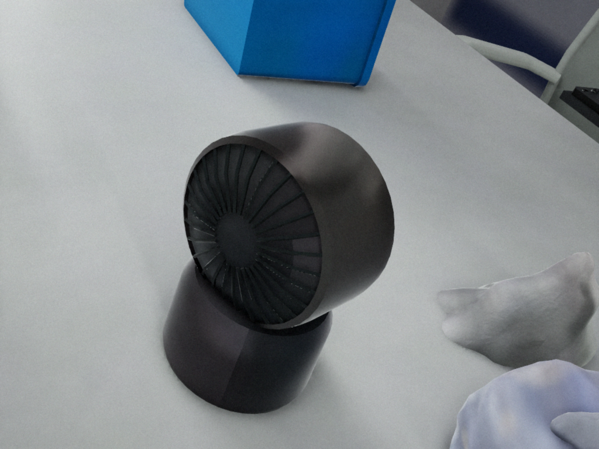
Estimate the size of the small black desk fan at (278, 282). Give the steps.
Actual size ≈ 14.3 cm
Opposite edges: (258, 413), (303, 121)
Size in the image = √((303 - 258)² + (413 - 121)²) = 295 px
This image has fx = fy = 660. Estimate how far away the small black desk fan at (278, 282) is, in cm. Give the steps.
Distance = focal length × actual size / size in the image = 660 × 14.3 / 295 = 32.0 cm
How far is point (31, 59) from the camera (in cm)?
52.8
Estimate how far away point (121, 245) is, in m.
0.391
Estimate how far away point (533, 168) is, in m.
0.686
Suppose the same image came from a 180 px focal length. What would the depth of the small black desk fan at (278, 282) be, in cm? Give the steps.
Distance = focal length × actual size / size in the image = 180 × 14.3 / 295 = 8.7 cm
